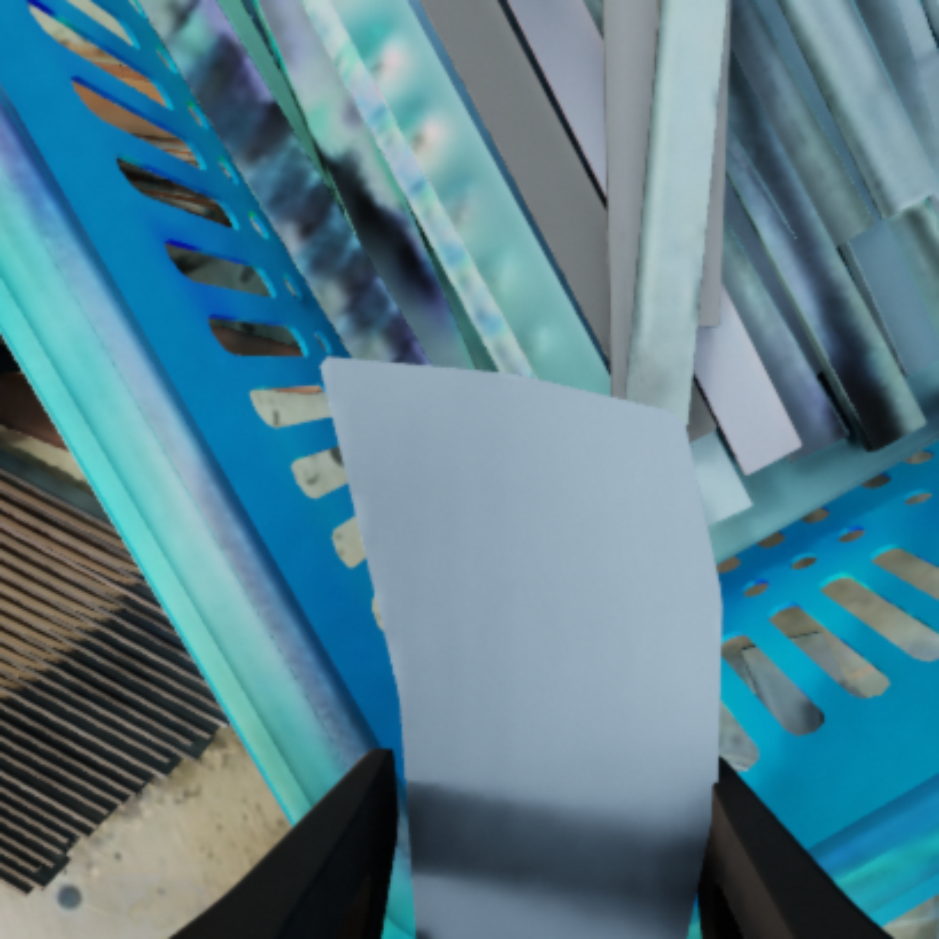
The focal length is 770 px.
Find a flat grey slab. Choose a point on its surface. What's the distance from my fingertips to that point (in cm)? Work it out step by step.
Where the fingertips would meet: pixel (545, 787), depth ≈ 10.4 cm
Flat grey slab: pixel (529, 669), depth ≈ 9.2 cm
Forward = object depth - fingertip depth = 9.2 - 10.4 = -1.2 cm
Right of the fingertips ≈ -0.2 cm
Down from the fingertips ≈ -2.0 cm
Total distance = √(forward² + right² + down²) = √((-1.2)² + (-0.2)² + (-2.0)²) = 2.3 cm
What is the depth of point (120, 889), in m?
0.311
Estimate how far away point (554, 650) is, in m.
0.092
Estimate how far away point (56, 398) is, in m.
0.131
